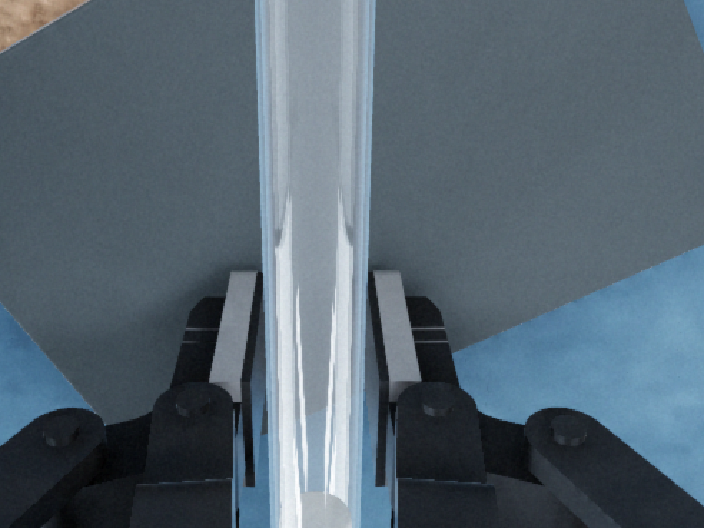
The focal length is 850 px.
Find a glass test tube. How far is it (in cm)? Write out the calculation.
Location: (325, 364)
Opposite edges: (260, 203), (369, 203)
Apparent span = 369 − 260 = 109 px
True span ≈ 1.9 cm
Depth = focal length × true span / apparent span = 850 × 1.9 / 109 = 14.8 cm
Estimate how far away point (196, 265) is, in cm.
17.2
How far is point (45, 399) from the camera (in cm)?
22.2
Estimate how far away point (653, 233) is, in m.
0.169
